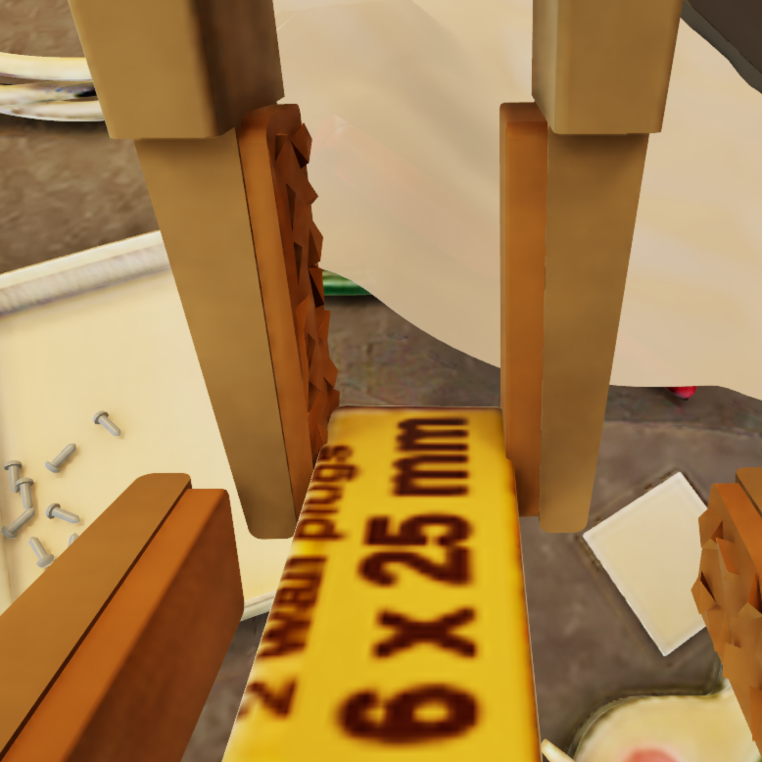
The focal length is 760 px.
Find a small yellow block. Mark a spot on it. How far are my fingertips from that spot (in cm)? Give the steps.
Where the fingertips would meet: at (466, 545), depth ≈ 6.4 cm
Small yellow block: at (390, 519), depth ≈ 5.8 cm
Ahead = object depth − fingertip depth = 5.8 − 6.4 = -0.6 cm
Right of the fingertips ≈ -0.6 cm
Down from the fingertips ≈ -0.3 cm
Straight-line distance = √(ahead² + right² + down²) = √((-0.6)² + (-0.6)² + (-0.3)²) = 0.9 cm
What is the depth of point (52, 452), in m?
0.211
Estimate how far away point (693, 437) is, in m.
0.217
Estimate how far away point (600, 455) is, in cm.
21.5
